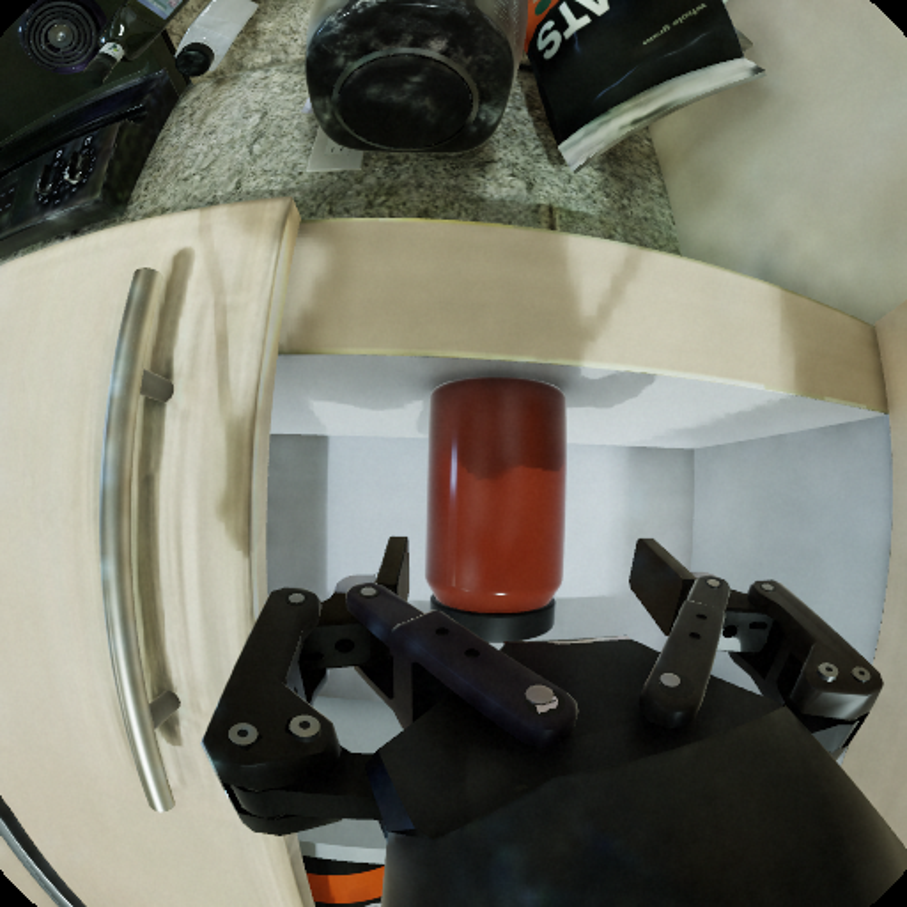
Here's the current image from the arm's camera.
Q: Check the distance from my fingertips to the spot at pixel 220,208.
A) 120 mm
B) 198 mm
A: B)
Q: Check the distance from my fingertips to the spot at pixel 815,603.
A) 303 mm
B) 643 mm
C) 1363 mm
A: A)
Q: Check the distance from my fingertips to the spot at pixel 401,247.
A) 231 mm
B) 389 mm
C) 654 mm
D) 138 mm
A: D)
